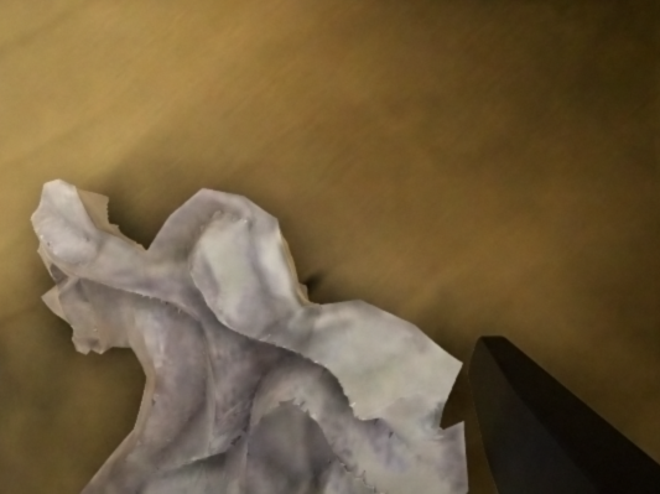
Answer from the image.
**Is the point at column 53, row 88 to the gripper's left or to its right?
Options: right | left**
left

**Measure the sideways offset of the point at column 175, row 221 from the jaws. I need it in centimeters.**
Left: 0.9 cm

**Along the approach direction, how far is the point at column 482, row 147 past the fingertips?
Options: 10.1 cm | 5.1 cm**
5.1 cm

**Sideways adjustment for the point at column 482, row 147?
Options: right: 5.8 cm | left: 5.8 cm**
right: 5.8 cm

**Would a 3 cm advance of the TCP along its approach vector fall short of the point at column 53, row 88?
Options: Yes | No**
Yes

